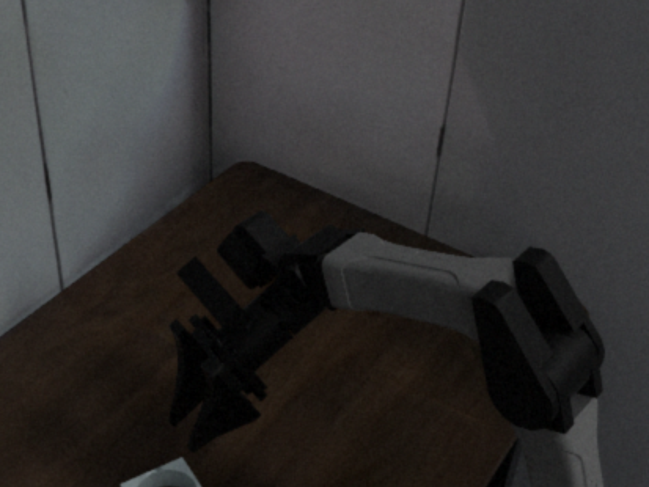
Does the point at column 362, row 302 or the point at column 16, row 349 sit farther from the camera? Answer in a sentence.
Depth comparison of the point at column 362, row 302 and the point at column 16, row 349: the farther is the point at column 16, row 349.

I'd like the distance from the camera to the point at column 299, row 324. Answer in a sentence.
Measured from the camera, the point at column 299, row 324 is 1.03 m away.

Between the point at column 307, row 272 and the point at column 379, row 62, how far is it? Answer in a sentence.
Going straight from the point at column 379, row 62 to the point at column 307, row 272 covers 0.49 m.

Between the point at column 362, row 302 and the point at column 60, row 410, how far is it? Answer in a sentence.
The straight-line distance between the point at column 60, row 410 and the point at column 362, row 302 is 0.43 m.

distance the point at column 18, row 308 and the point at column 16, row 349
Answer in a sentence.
distance from the point at column 18, row 308 to the point at column 16, row 349 is roughly 0.06 m

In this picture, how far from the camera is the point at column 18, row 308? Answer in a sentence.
The depth of the point at column 18, row 308 is 1.27 m.

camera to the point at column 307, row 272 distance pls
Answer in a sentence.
The point at column 307, row 272 has a depth from the camera of 0.96 m.

